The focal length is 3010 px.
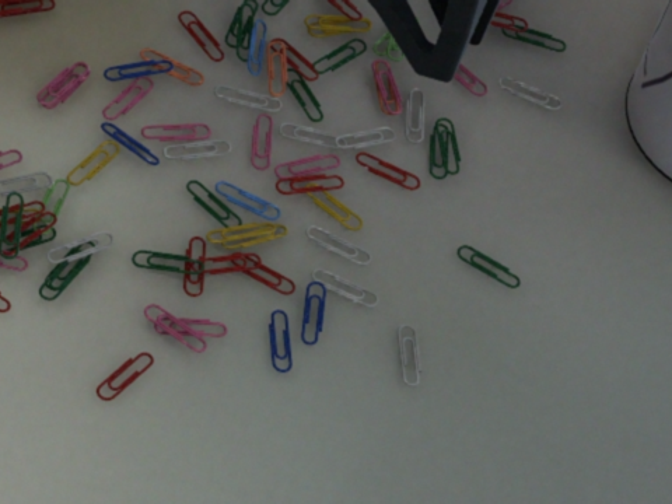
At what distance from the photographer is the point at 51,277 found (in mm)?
1103

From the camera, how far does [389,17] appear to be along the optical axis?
42.76 inches

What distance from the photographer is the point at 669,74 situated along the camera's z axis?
1.165 m

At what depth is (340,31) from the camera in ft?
3.945

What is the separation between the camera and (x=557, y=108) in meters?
1.202

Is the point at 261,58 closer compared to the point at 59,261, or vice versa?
the point at 59,261

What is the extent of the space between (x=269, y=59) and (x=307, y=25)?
2.5cm

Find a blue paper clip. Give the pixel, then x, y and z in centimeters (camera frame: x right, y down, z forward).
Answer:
(318, 326), at (-0.6, 2.8, 111.7)

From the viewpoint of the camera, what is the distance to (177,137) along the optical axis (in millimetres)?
1155

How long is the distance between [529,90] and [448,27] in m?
0.138

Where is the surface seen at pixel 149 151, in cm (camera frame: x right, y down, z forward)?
(-7.1, -3.8, 114.7)

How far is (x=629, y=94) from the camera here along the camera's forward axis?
1.210m

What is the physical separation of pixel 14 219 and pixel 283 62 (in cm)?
13.7

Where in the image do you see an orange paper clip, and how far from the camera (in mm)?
[283,63], 1181 mm

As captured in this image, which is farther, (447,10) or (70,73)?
(70,73)

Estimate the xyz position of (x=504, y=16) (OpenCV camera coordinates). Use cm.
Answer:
(6.8, -9.6, 122.1)

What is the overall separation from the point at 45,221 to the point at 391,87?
0.520 ft

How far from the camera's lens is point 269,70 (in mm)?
1180
